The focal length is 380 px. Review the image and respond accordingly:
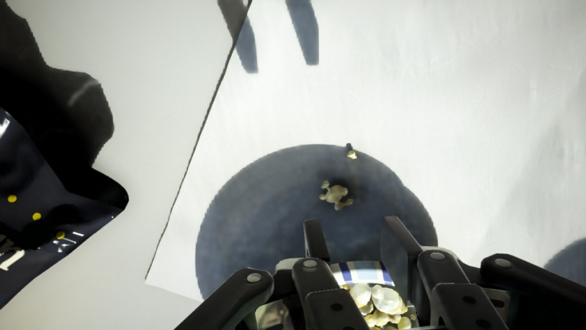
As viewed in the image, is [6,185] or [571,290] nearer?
[571,290]

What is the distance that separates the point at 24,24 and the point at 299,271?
0.19 m

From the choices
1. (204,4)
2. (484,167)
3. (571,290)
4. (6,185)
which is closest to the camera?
(571,290)

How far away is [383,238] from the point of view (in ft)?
0.54

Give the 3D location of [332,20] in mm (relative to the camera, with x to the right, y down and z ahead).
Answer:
(21, -75, 197)

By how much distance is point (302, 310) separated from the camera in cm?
12.0

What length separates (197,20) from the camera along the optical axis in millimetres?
196

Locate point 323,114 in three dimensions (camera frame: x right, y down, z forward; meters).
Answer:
(0.017, -0.028, 0.209)

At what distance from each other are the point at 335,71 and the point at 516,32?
0.10 metres

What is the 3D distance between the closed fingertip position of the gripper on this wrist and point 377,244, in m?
0.07

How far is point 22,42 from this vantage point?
195 millimetres

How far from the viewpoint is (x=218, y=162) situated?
0.21m

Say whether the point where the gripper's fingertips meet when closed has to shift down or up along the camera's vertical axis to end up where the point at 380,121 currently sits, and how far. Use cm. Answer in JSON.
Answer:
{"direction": "up", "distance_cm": 5.7}

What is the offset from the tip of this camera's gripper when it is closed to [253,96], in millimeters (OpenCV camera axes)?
(-47, -70, 34)

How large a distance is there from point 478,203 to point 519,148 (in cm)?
3.9

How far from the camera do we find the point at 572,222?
0.761ft

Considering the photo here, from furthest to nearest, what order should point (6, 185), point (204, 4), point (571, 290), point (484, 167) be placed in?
point (484, 167)
point (204, 4)
point (6, 185)
point (571, 290)

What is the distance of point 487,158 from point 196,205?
17.0cm

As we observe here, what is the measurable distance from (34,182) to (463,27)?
22.3cm

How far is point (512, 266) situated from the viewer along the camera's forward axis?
0.382 ft

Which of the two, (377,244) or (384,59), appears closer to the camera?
(384,59)

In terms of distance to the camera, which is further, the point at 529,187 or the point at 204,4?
the point at 529,187

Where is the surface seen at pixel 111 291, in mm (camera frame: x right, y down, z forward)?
(-111, 78, 232)

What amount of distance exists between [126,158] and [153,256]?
0.201 feet

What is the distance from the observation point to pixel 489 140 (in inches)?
8.49

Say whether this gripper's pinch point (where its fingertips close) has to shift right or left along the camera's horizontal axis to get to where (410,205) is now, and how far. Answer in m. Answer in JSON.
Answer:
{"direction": "right", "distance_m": 0.044}

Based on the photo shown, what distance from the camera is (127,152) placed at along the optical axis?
211 mm
